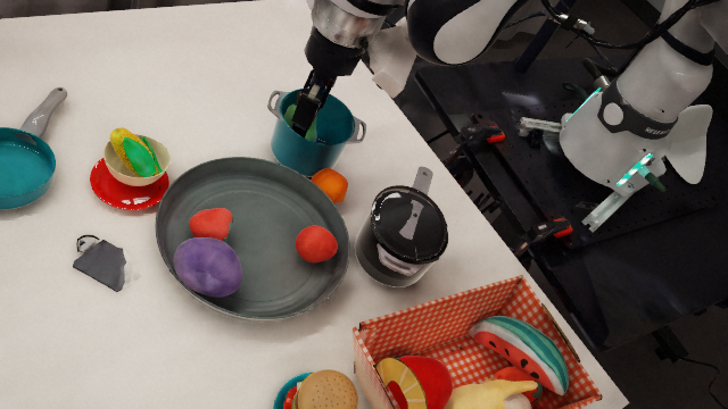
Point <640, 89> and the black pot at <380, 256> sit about 496 millimeters from each other.
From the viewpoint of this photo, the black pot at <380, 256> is 806 millimeters away.
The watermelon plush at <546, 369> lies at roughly 762 millimeters from the camera.
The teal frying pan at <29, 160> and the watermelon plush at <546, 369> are 687 millimeters apart.
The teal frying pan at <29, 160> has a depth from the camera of 795 millimeters.
